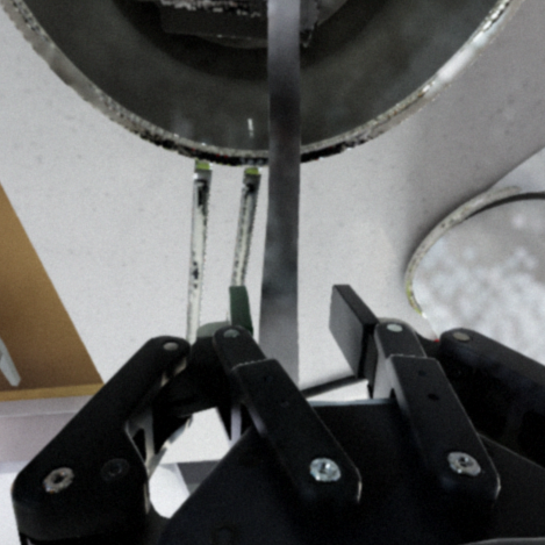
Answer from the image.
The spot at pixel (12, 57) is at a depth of 0.210 m.
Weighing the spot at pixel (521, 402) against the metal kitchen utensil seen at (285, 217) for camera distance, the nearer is the spot at pixel (521, 402).
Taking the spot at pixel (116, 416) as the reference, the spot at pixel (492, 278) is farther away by 0.192 m.
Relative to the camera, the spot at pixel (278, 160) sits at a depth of 0.155 m.
